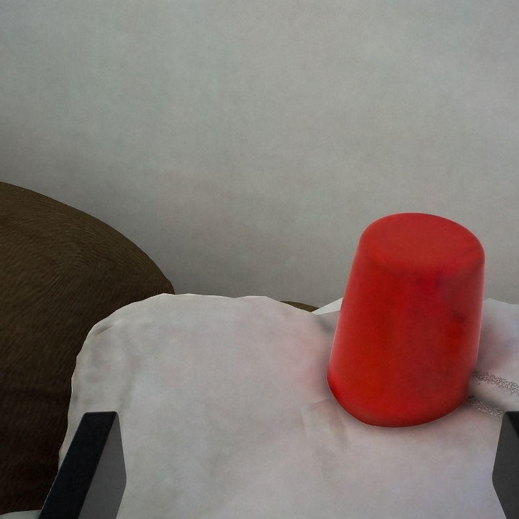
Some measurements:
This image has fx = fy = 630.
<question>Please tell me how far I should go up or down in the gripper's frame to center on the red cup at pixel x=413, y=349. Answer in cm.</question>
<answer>5.2 down</answer>
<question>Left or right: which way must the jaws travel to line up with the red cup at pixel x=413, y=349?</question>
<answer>right</answer>
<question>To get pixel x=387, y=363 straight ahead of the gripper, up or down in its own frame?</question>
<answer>down</answer>
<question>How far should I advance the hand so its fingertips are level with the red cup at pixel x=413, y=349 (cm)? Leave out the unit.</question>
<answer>10.6</answer>
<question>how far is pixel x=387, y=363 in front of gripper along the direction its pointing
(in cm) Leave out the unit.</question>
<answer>10.9</answer>
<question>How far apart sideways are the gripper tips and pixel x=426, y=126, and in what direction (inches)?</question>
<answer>4.3 to the right</answer>
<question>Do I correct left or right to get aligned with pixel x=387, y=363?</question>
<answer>right</answer>
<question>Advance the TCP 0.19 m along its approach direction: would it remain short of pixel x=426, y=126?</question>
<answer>yes</answer>
